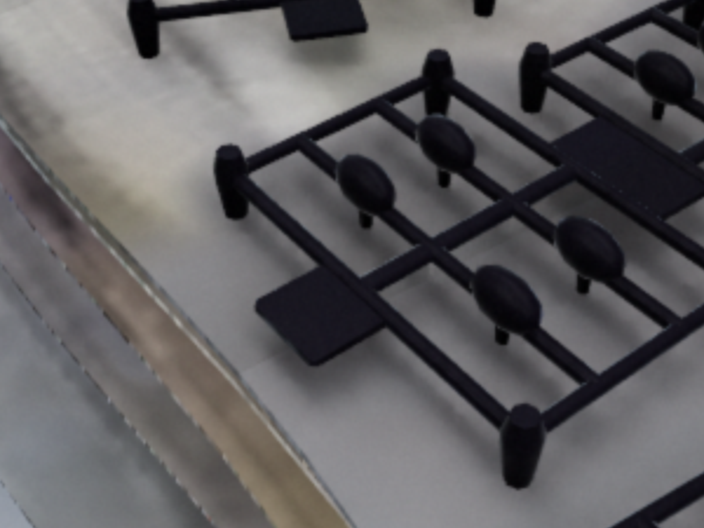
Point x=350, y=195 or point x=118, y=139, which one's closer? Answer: Point x=350, y=195
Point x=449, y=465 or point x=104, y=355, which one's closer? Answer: Point x=449, y=465
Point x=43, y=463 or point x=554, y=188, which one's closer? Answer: Point x=554, y=188
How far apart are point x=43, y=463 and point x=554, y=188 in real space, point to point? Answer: About 10.2 cm
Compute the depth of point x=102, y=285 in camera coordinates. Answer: About 18.1 cm
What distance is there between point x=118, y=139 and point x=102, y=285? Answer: About 2.3 cm
